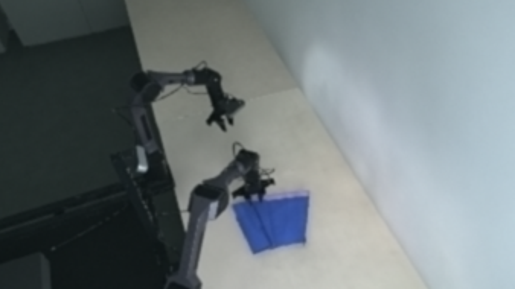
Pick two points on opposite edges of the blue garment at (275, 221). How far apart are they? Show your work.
Real span ≈ 25.2 cm
Endpoints: (239, 225), (307, 219)
Apparent span = √((307 − 239)² + (225 − 219)²) = 68 px
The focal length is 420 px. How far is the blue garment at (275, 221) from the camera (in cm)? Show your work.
Depth = focal length × real span / apparent span = 420 × 25.2 / 68 = 155.6 cm
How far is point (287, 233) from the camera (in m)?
1.496
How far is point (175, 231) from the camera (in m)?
2.437
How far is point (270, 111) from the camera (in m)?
1.934
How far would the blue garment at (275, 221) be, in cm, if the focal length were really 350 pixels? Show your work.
Depth = focal length × real span / apparent span = 350 × 25.2 / 68 = 129.7 cm
